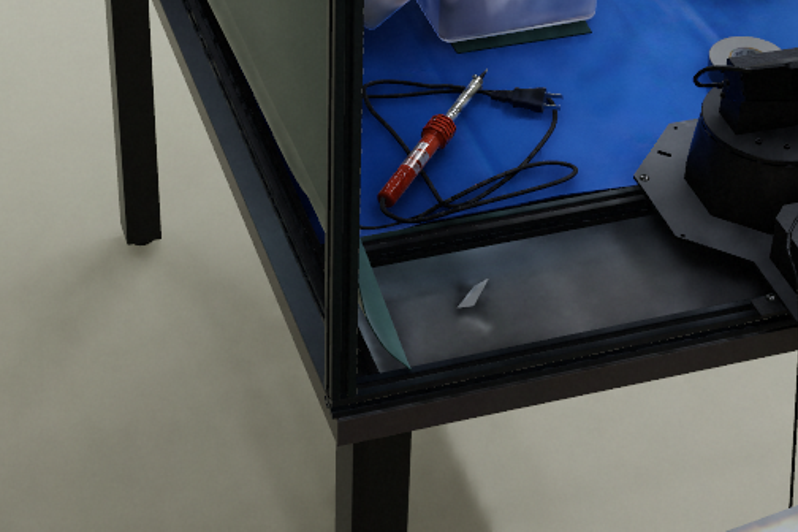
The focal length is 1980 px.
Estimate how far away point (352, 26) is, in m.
1.313
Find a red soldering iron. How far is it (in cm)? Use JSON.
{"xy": [444, 124], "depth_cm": 177.3}
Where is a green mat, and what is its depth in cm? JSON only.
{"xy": [531, 37], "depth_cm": 192.9}
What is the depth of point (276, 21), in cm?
155.0
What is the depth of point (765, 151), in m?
1.602
